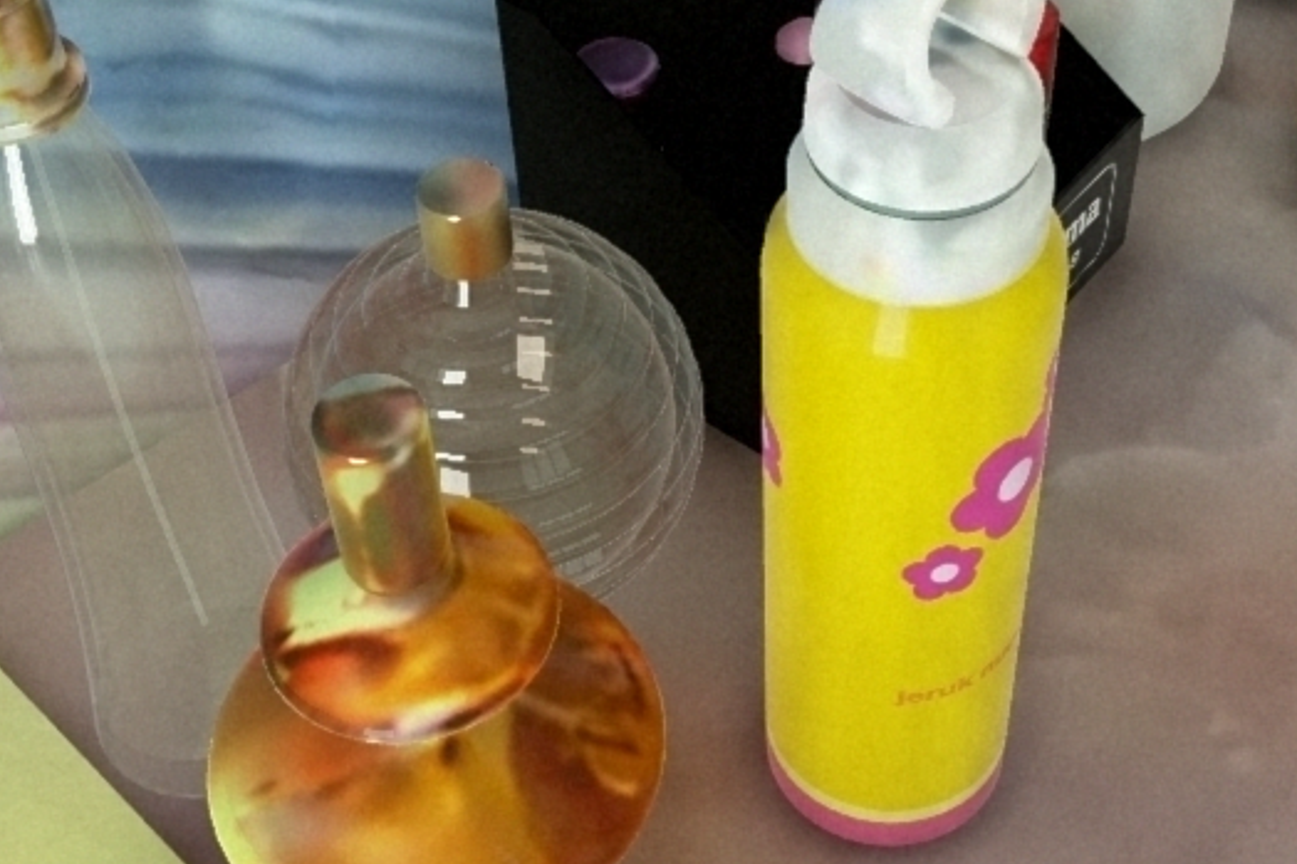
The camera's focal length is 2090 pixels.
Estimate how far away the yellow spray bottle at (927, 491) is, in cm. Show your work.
Physical span: about 4.5 cm
Edge pixels: (765, 483), (1039, 497)
Span in the image = sqrt((1039 - 765)^2 + (497 - 483)^2) = 274 px
Depth = focal length * physical span / span in the image = 2090 * 4.5 / 274 = 34.3 cm
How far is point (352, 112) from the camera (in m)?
0.470
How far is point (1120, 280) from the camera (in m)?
0.508
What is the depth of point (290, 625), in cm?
33.5
